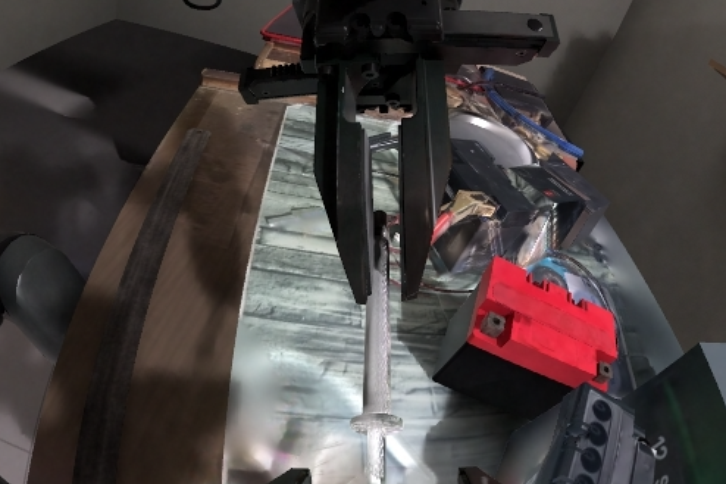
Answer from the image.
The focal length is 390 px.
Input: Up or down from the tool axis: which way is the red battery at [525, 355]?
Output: Down
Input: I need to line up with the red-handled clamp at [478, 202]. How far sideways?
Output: 6.7 cm to the right
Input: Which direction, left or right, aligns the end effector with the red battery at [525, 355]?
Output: Right
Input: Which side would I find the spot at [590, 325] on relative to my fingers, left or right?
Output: Right
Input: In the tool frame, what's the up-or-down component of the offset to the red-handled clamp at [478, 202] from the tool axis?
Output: 5.0 cm up
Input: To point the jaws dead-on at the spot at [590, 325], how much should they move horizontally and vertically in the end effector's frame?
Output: 14.5 cm to the right; 3.5 cm down
